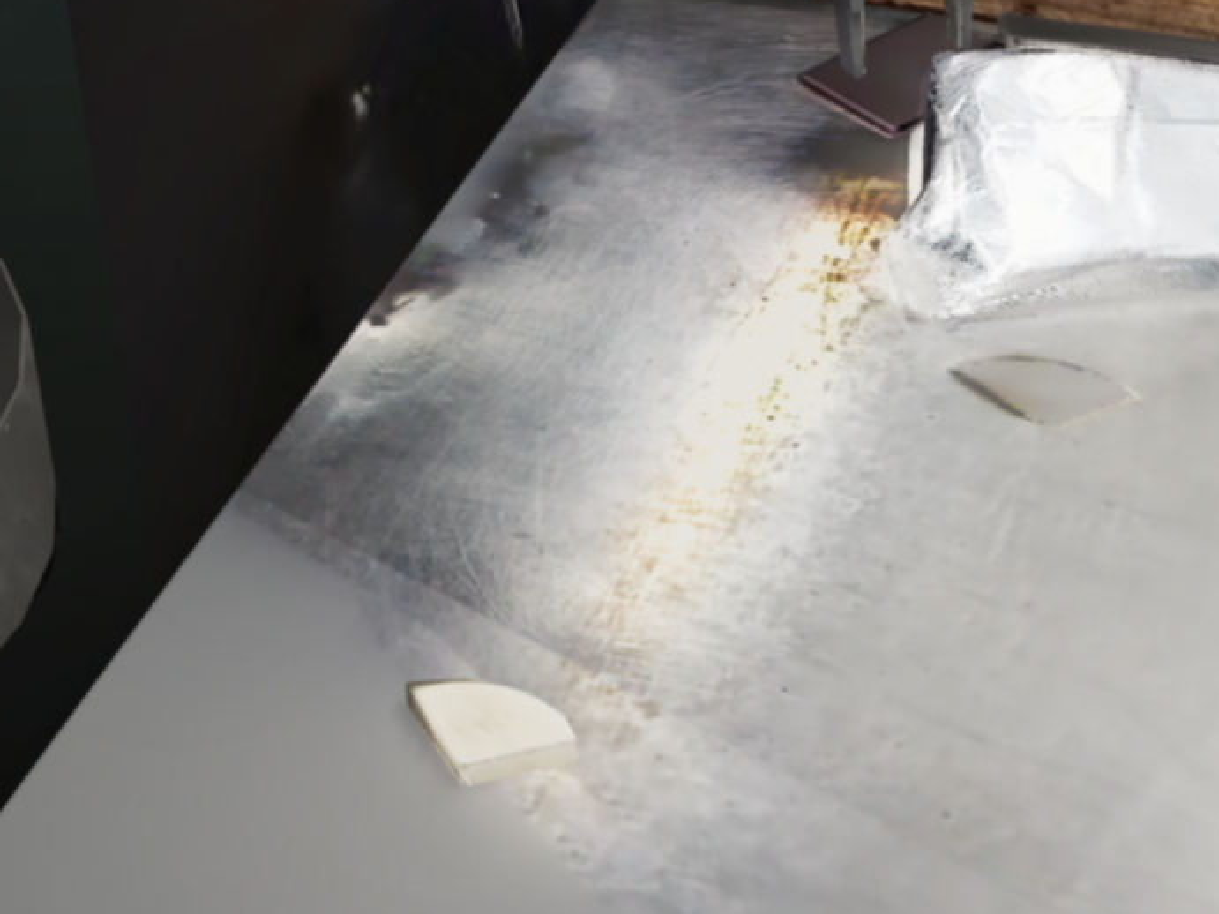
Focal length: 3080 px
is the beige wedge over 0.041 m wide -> yes
